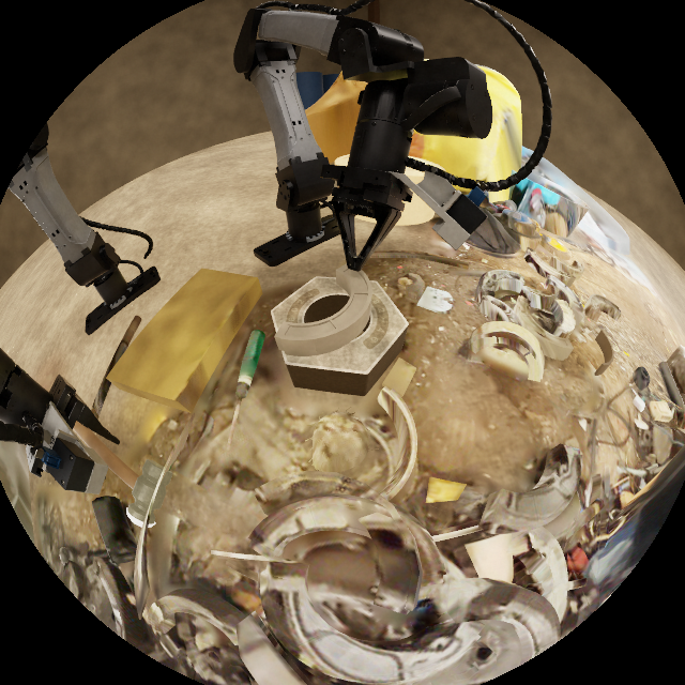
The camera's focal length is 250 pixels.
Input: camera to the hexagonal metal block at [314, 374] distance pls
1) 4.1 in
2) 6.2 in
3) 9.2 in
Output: 3
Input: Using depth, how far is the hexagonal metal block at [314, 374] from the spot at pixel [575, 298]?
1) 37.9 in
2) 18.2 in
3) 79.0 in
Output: 2
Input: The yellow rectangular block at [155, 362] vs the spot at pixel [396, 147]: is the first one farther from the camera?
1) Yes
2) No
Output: 1
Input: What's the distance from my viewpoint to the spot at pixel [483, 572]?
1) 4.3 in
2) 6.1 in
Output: 1
